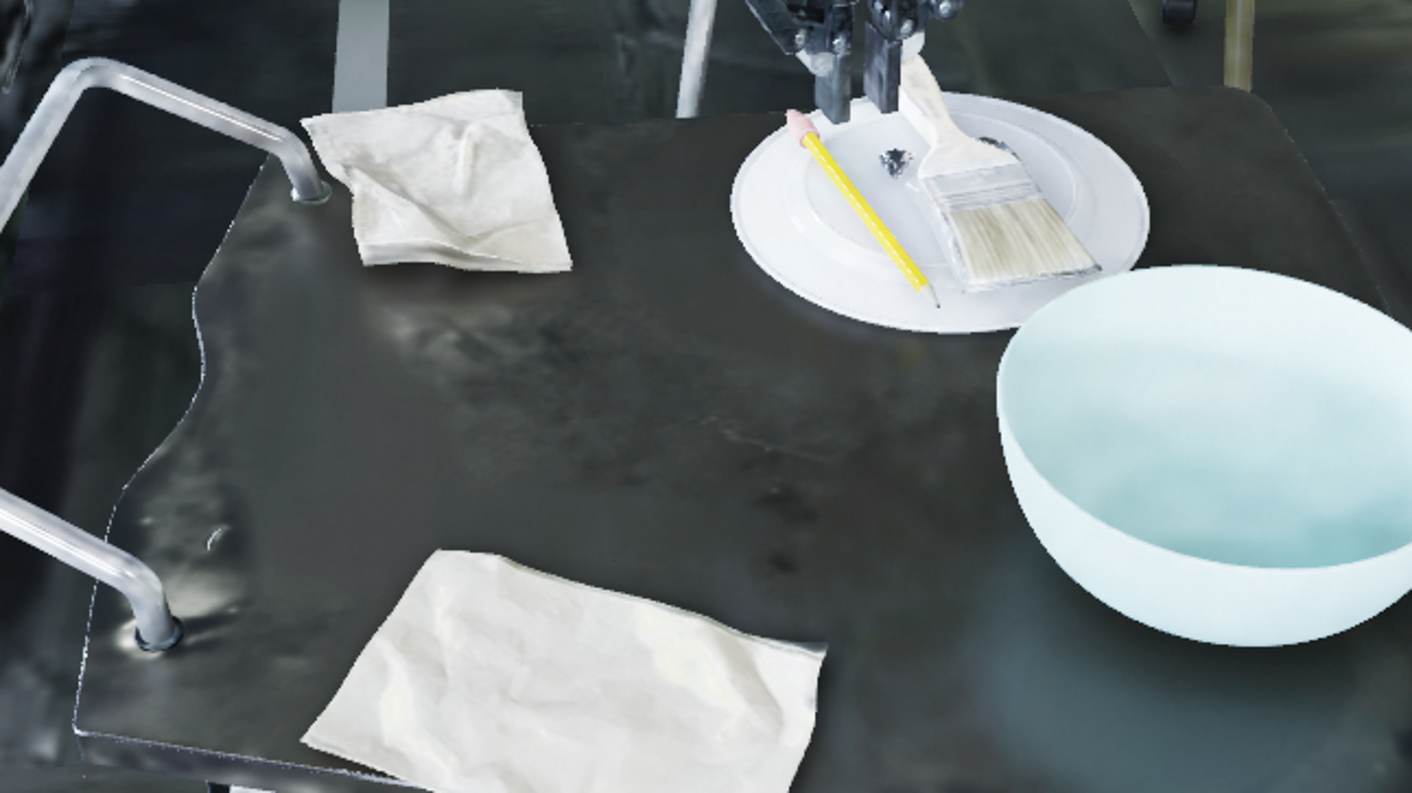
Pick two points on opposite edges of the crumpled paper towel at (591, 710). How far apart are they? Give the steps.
True size ≈ 16.4 cm
Opposite edges: (365, 650), (797, 766)
Apparent size = √((797 − 365)² + (766 − 650)²) = 447 px
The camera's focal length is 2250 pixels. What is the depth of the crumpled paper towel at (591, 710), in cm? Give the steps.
Distance = focal length × true size ÷ apparent size = 2250 × 16.4 ÷ 447 = 82.6 cm
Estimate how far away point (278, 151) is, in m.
1.041
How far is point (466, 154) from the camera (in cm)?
107.1
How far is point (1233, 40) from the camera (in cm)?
192.1
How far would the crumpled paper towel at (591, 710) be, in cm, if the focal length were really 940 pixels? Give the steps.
Distance = focal length × true size ÷ apparent size = 940 × 16.4 ÷ 447 = 34.5 cm
